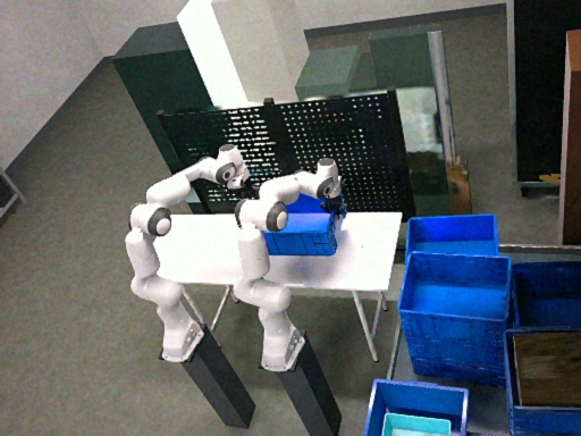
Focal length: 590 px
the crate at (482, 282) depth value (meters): 2.52
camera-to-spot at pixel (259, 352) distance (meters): 3.58
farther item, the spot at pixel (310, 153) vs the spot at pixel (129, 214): spot at pixel (310, 153)
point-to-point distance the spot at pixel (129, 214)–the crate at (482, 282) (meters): 1.51
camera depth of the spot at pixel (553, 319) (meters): 2.31
